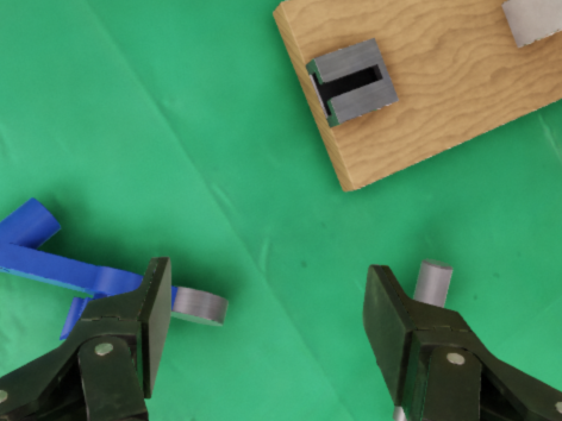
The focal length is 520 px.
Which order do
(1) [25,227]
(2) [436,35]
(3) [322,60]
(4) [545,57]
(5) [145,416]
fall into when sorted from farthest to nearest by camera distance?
(4) [545,57] → (2) [436,35] → (3) [322,60] → (1) [25,227] → (5) [145,416]

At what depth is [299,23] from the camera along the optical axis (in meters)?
0.241

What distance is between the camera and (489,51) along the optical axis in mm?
277

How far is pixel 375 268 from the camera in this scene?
0.155 metres

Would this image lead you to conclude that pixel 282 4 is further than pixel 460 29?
No

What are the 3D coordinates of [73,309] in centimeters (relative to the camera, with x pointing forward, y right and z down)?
(20.1, -8.1, 3.9)

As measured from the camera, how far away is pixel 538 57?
0.944ft

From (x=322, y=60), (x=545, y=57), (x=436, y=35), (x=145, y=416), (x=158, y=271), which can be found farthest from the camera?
(x=545, y=57)

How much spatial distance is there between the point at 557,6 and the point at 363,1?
0.094 m

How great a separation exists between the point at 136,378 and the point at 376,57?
19.0cm

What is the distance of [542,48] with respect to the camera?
0.948ft

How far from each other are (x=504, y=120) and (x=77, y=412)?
0.829 feet

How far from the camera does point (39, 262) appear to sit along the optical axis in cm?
19.3

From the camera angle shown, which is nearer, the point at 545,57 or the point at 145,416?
the point at 145,416

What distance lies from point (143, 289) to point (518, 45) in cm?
24.8

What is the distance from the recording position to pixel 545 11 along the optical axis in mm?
260

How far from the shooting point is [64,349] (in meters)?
0.109

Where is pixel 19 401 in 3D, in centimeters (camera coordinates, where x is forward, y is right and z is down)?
(9.4, -4.8, 3.5)

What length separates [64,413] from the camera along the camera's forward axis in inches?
3.95

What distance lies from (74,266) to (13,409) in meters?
0.111

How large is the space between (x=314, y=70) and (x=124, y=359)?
0.166 meters

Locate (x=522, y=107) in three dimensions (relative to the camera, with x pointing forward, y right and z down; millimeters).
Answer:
(282, 130, -56)

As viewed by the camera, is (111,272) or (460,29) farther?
(460,29)
